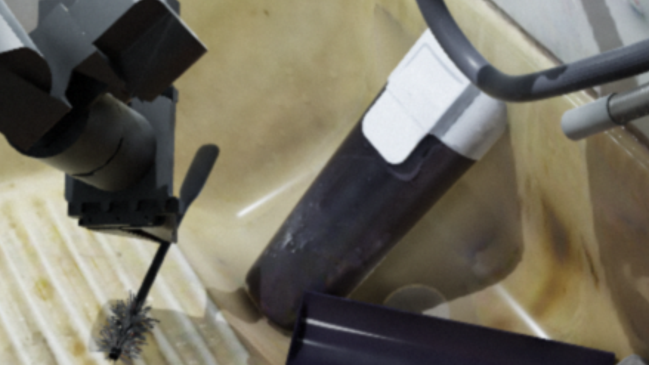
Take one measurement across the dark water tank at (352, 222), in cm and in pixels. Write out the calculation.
Actual size ≈ 9.8 cm
Endpoints: (310, 185), (388, 253)
Size in the image = √((388 - 310)² + (253 - 185)²) = 103 px
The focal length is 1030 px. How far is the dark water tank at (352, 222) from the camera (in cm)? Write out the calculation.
Depth = focal length × actual size / size in the image = 1030 × 9.8 / 103 = 98.0 cm
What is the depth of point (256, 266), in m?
1.004
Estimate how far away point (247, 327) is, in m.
0.940
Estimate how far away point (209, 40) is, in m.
0.986
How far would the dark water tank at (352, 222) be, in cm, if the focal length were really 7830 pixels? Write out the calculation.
Depth = focal length × actual size / size in the image = 7830 × 9.8 / 103 = 745.0 cm
